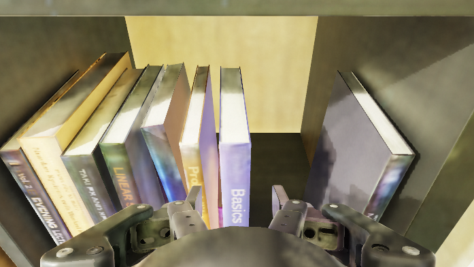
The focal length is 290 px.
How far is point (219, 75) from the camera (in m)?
0.595
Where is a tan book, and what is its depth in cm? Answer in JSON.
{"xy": [61, 130], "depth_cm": 23.2}
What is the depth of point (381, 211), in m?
0.254
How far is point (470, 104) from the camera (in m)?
0.176
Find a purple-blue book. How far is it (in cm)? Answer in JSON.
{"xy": [237, 193], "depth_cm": 25.4}
